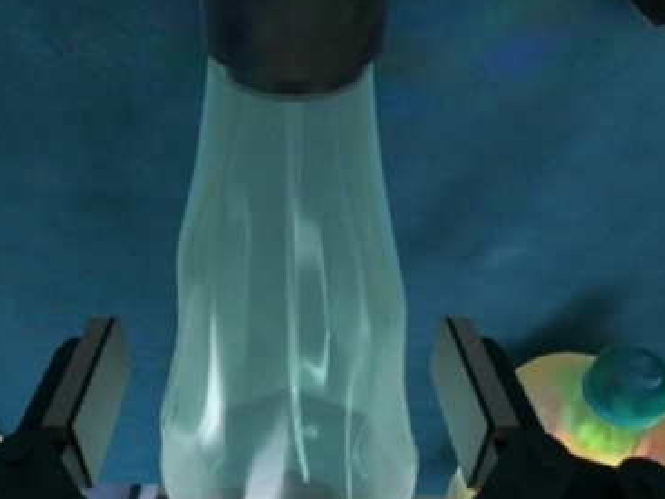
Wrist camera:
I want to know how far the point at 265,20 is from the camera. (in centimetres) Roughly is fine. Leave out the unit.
7
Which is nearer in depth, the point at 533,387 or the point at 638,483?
point at 638,483
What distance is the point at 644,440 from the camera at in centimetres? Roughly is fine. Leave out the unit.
19
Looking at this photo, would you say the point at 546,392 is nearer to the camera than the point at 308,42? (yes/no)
no
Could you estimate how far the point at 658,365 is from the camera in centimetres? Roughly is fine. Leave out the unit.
17
